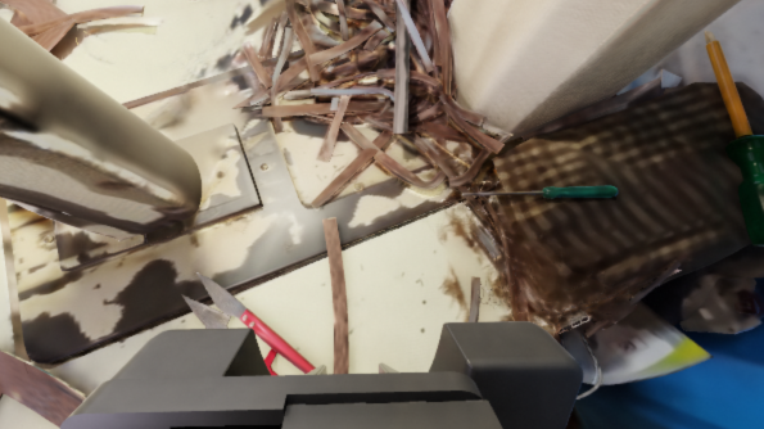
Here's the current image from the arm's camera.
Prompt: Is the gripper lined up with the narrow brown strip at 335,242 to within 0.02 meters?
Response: nope

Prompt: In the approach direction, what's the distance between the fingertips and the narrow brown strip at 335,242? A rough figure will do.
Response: Around 7 centimeters forward.

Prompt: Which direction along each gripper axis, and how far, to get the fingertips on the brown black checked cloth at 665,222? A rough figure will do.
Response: In the gripper frame, the offset from the fingertips to the brown black checked cloth at 665,222 is 24 centimeters to the right, 6 centimeters up and 7 centimeters forward.

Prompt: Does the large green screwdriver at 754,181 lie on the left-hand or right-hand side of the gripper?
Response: Going by the photo, right.

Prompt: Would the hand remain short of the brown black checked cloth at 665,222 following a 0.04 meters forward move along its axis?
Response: yep

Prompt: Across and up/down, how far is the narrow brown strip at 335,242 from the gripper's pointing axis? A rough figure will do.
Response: You'd move 1 centimeter to the left and 5 centimeters up.

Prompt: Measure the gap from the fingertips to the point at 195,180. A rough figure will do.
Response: The gap is 17 centimeters.

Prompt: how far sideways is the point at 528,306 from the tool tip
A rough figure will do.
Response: Maybe 13 centimeters to the right.

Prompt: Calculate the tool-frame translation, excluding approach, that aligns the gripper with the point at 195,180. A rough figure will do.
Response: The sideways and vertical offset from the gripper's axis to the point at 195,180 is 12 centimeters to the left and 10 centimeters up.

